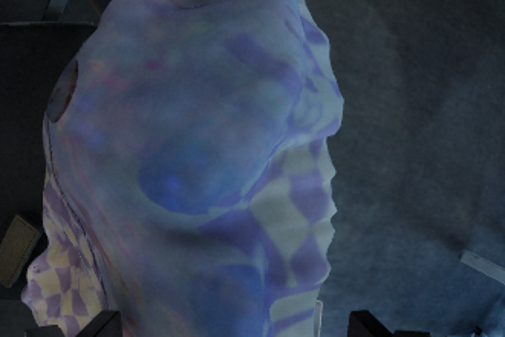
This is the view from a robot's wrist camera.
distance left right from fingers to the point at (57, 236)?
4.0 in left
How far the fingers are from the point at (45, 270)?
4.8 in
What's the horizontal offset of the point at (54, 202) from the tool tip in this view?
3.5 in left
For the point at (54, 202), give the up-or-down offset from the gripper's boresight in the wrist image.
1.9 in up
0.5 in forward along the gripper axis — would that still leave it short of the point at (54, 202)?
Yes
how far ahead of the gripper tips is the point at (57, 236) along its axis
1.9 in
